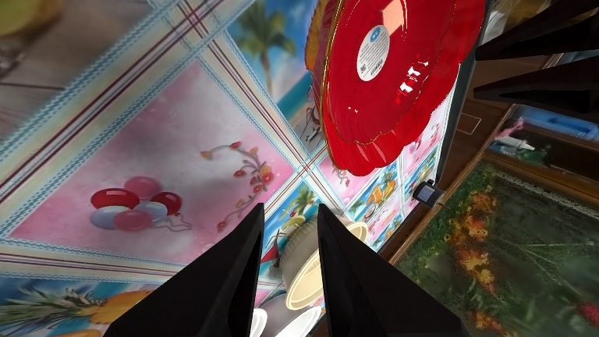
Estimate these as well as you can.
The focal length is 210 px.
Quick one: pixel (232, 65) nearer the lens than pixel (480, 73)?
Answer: yes
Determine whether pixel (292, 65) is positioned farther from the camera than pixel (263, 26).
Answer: yes
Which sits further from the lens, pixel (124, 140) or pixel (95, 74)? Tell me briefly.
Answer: Pixel (124, 140).
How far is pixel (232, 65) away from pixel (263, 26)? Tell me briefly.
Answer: approx 2.9 cm
